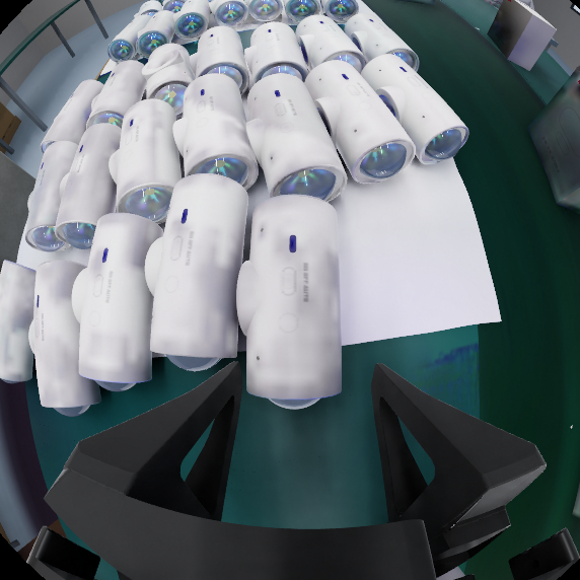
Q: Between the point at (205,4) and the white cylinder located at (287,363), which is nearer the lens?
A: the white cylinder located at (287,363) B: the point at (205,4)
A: A
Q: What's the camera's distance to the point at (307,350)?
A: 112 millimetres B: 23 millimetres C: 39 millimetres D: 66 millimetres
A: A
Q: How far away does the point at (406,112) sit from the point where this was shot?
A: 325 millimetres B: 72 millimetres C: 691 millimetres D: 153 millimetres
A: D
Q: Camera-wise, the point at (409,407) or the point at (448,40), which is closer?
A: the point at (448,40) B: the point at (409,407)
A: B
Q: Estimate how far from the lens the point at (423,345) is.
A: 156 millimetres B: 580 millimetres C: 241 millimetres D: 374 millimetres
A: A
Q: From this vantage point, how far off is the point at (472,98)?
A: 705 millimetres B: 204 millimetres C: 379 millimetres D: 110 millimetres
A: B
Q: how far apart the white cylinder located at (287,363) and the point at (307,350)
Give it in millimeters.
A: 10 millimetres
